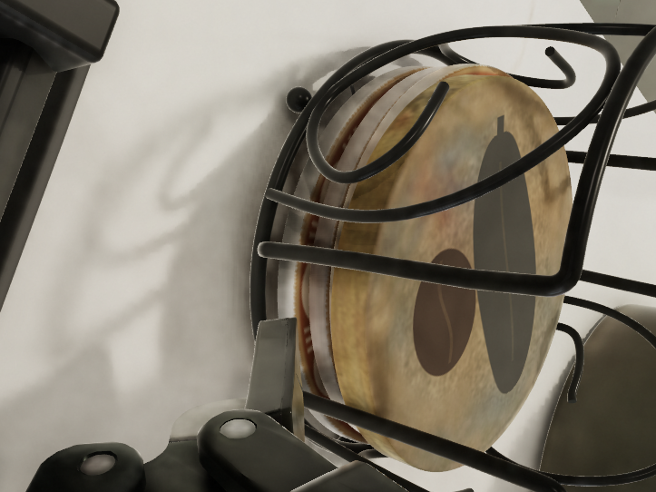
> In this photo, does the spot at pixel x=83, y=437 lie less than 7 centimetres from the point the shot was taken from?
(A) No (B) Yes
A
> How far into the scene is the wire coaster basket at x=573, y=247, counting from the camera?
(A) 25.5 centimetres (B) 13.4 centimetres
B
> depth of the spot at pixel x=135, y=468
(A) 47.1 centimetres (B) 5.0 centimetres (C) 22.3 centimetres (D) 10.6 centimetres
D
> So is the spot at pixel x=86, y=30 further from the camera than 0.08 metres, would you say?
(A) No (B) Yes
B
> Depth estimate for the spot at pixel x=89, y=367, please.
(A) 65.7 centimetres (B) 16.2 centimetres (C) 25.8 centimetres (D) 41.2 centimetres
B
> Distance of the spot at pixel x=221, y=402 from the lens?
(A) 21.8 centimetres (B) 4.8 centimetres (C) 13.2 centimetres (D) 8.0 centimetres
C
